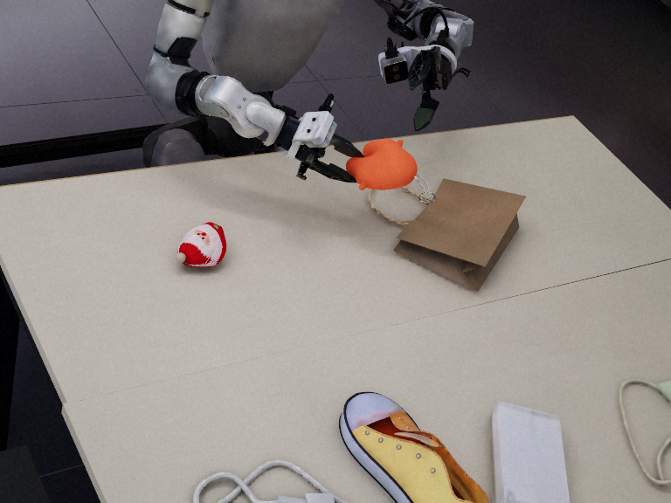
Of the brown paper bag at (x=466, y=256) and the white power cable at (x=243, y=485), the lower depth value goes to the white power cable.
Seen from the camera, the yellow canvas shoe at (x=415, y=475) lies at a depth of 4.1 feet.
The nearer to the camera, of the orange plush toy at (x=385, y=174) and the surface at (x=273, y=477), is the surface at (x=273, y=477).
